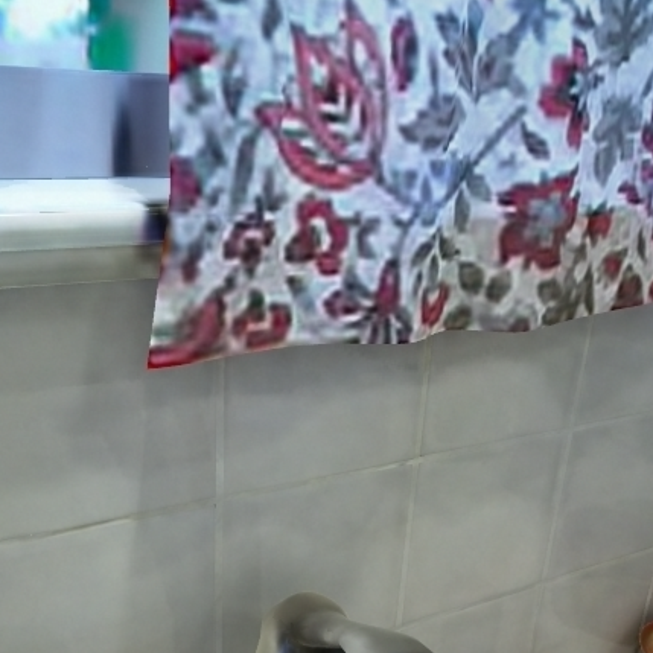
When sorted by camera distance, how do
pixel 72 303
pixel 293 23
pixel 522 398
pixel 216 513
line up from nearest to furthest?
pixel 293 23 < pixel 72 303 < pixel 216 513 < pixel 522 398

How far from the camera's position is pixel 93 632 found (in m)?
0.301

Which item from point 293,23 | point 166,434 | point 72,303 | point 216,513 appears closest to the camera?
point 293,23

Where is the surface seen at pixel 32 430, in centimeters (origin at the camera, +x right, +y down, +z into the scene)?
(-11.8, 4.2, 26.1)

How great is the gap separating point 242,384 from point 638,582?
361 millimetres

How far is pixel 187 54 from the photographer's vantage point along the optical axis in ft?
0.673

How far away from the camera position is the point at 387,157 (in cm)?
24.9

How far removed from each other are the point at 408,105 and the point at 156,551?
0.723ft

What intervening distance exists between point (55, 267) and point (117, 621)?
175mm

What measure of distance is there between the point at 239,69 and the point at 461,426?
0.762ft

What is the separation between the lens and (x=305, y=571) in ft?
1.149

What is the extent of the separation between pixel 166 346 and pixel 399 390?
0.151 meters

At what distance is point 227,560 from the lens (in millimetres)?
325

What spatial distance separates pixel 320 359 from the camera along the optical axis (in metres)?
0.318

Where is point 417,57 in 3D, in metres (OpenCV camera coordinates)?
(0.031, -0.094, 0.240)

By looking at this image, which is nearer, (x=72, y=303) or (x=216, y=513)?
(x=72, y=303)

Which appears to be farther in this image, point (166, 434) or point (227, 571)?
point (227, 571)

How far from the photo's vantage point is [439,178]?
0.257 metres

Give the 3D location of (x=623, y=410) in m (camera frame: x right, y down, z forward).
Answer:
(0.182, 0.052, 0.434)

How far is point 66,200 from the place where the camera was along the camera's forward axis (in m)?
0.238

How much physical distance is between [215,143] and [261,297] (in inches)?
2.26

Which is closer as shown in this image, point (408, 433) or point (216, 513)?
point (216, 513)

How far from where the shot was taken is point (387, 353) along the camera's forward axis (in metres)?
0.335
